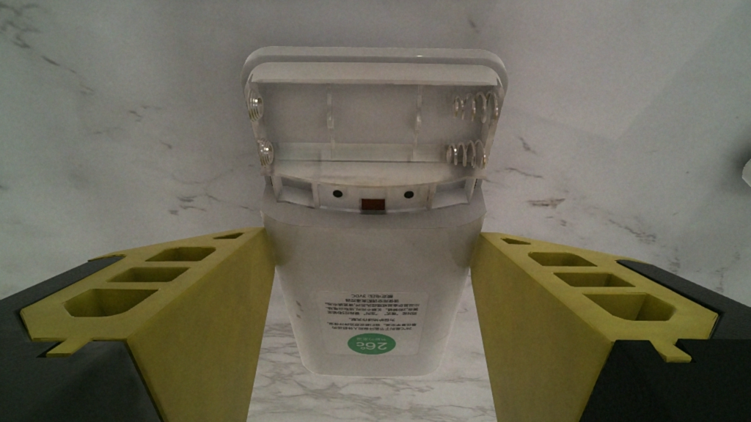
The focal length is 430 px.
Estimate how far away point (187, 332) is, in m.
0.066
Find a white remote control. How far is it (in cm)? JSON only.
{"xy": [342, 213], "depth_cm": 10.1}
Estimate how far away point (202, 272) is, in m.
0.073
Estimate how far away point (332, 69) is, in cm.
8.1
